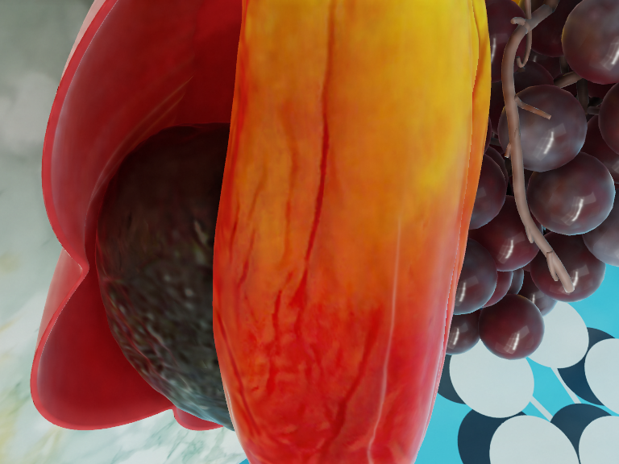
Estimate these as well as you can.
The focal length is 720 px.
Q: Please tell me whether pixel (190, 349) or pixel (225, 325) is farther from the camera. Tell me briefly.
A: Pixel (190, 349), I'd say.
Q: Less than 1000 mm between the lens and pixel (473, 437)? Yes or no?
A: yes
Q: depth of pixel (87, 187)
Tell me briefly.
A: Depth: 141 mm.
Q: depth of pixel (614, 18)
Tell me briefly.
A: Approximately 130 mm.
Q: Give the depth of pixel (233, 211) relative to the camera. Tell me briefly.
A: Roughly 122 mm from the viewpoint.
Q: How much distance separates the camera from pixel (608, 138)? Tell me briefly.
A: Roughly 144 mm from the viewpoint.
